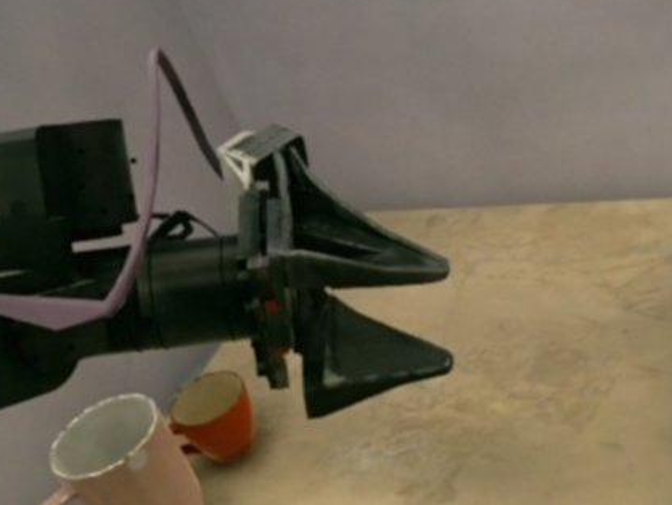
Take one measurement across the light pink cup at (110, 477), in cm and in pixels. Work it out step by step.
True span ≈ 10.4 cm
Edges: (56, 477), (196, 477)
Apparent span = 196 − 56 = 140 px
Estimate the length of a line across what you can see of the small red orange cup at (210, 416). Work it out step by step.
True span ≈ 6.8 cm
Edges: (168, 416), (254, 416)
Apparent span = 254 − 168 = 86 px
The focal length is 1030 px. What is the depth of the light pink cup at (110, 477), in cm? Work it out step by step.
Depth = focal length × true span / apparent span = 1030 × 10.4 / 140 = 76.5 cm
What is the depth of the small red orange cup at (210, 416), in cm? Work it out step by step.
Depth = focal length × true span / apparent span = 1030 × 6.8 / 86 = 81.4 cm
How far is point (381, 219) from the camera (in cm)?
108.7
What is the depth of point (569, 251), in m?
0.930
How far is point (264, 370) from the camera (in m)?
0.535
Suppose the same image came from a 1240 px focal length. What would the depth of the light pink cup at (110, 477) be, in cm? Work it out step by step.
Depth = focal length × true span / apparent span = 1240 × 10.4 / 140 = 92.1 cm
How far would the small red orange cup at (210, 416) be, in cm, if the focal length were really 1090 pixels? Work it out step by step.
Depth = focal length × true span / apparent span = 1090 × 6.8 / 86 = 86.2 cm
